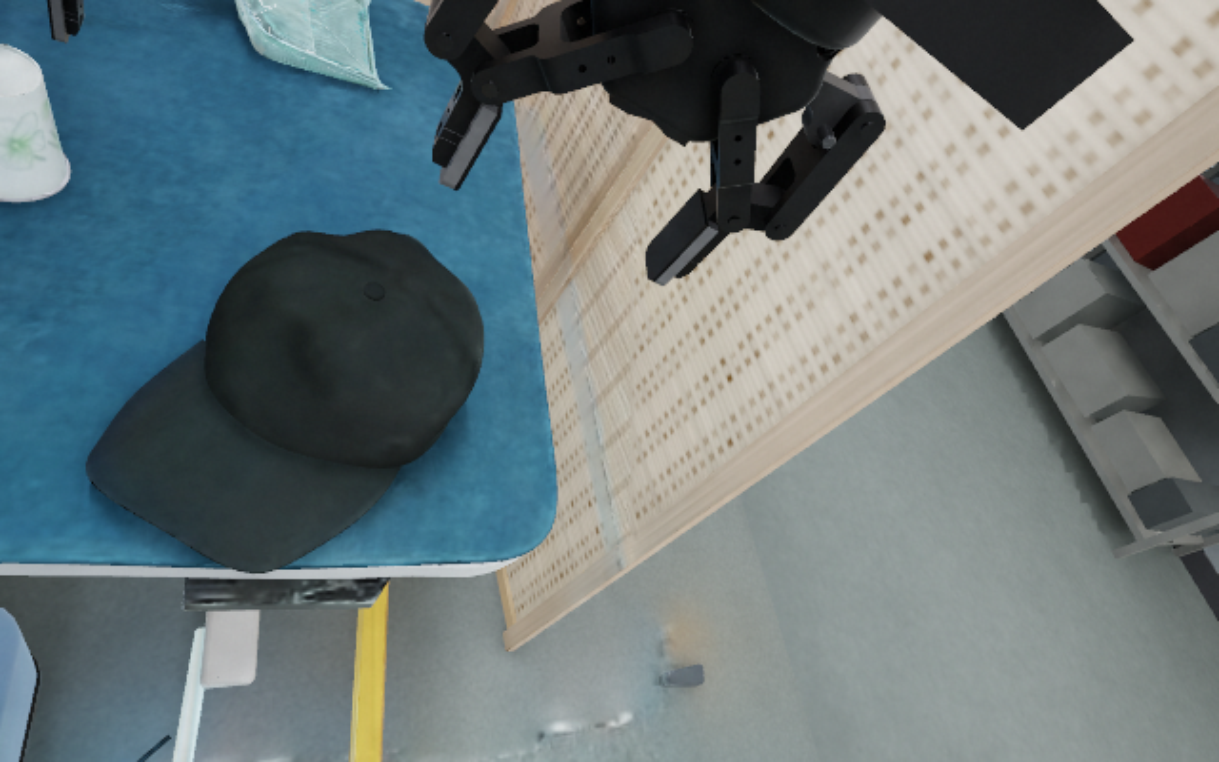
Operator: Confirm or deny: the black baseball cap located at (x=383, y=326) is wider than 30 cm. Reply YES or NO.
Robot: NO
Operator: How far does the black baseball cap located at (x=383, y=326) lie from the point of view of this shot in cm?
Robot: 46.5 cm
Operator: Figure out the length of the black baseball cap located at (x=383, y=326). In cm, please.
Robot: 24.8 cm
